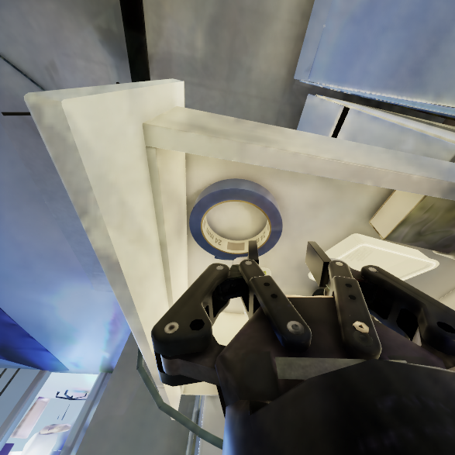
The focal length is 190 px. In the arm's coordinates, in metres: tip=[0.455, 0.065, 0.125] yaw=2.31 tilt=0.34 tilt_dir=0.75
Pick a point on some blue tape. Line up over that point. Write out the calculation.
Blue tape: at (206, 234)
Going straight down, the gripper lands at: (275, 218)
Offset right in the image ≈ -0.080 m
Offset up in the image ≈ -0.030 m
Image right, in the arm's axes = (cos(yaw), sin(yaw)) = (cos(2.31), sin(2.31)) = (-0.674, 0.739)
Image up, in the arm's axes = (-sin(yaw), cos(yaw)) = (-0.739, -0.674)
Move = offset right · image right + offset up · image up = -0.080 · (-0.674, 0.739) + (-0.030) · (-0.739, -0.674) = (0.076, -0.039) m
Goal = tip + move = (0.455, 0.065) + (0.076, -0.039) = (0.531, 0.026) m
Length of the move = √(0.076² + (-0.039)²) = 0.085 m
Lined up before moving (within 0.02 m)? 0.085 ≥ 0.02, so no
